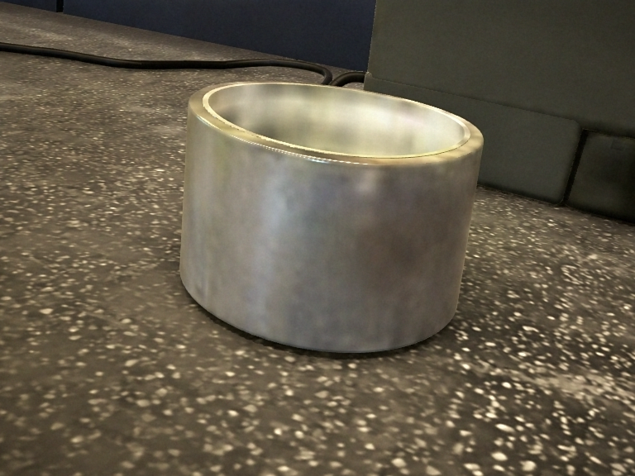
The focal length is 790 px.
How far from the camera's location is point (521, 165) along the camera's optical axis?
0.344m

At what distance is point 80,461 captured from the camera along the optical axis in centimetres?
14.4

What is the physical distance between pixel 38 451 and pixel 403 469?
69mm

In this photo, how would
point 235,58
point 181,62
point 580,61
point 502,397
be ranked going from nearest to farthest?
point 502,397 < point 580,61 < point 181,62 < point 235,58

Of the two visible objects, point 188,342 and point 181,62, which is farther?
point 181,62

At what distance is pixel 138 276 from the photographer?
220 millimetres

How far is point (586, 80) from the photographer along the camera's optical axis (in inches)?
12.70

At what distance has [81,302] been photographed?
20.1cm

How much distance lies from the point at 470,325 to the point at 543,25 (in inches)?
6.37

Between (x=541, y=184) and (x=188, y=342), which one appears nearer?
(x=188, y=342)

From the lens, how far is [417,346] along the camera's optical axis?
0.204 metres

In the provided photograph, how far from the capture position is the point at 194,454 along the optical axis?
0.493ft

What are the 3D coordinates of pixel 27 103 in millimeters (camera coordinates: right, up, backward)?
(-142, 66, -386)

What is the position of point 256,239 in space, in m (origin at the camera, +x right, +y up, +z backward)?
(-0.014, 0.000, -0.185)

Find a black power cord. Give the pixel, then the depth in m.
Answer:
(201, 64), 0.535 m

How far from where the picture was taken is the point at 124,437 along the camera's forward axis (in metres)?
0.152

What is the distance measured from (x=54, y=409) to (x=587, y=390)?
0.125 meters

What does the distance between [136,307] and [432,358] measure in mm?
77
